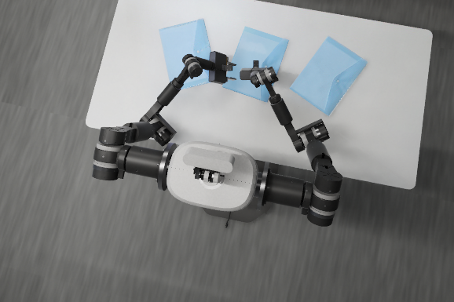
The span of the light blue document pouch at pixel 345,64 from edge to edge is 0.24 m.
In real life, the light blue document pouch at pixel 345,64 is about 0.34 m long.
